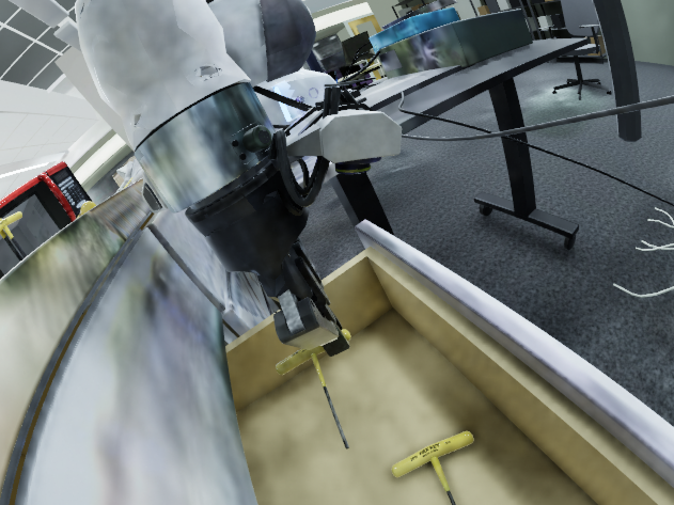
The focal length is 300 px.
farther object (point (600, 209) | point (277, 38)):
point (600, 209)
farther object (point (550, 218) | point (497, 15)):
point (550, 218)
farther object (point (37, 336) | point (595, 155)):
point (595, 155)
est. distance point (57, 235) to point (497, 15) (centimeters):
91.2
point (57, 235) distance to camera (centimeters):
11.6
